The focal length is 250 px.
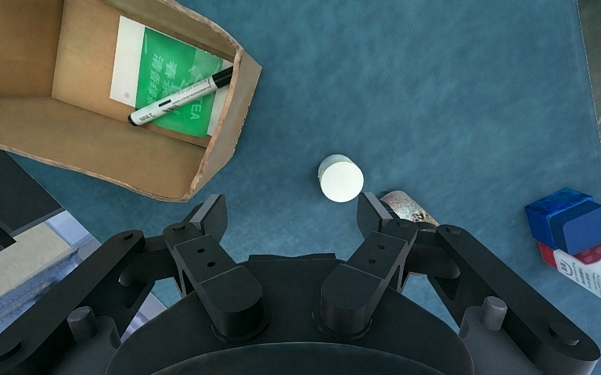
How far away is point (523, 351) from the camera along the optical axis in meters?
0.062

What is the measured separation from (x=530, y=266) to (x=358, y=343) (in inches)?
21.35

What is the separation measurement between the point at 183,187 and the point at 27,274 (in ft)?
5.630

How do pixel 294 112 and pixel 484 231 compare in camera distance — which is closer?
pixel 294 112

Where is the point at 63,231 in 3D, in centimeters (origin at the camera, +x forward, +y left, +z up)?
(86.5, 80.4, -15.0)

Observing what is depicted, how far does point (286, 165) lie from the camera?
357mm

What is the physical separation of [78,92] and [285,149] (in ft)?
0.855

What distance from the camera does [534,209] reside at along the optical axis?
377 mm

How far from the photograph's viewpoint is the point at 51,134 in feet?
0.732

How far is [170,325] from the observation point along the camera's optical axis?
63mm

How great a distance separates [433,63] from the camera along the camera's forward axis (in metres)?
0.318

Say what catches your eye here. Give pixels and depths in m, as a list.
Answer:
- blue block [563, 208]: 0.356 m
- white card [129, 82]: 0.307 m

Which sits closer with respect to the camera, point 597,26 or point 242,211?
point 242,211

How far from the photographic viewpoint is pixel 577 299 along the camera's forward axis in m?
0.464

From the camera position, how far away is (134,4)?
0.658 ft

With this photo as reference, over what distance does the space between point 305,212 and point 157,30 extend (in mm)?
291

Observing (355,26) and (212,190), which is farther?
(212,190)

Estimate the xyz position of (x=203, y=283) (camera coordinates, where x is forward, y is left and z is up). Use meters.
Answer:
(0.065, 0.025, -0.025)
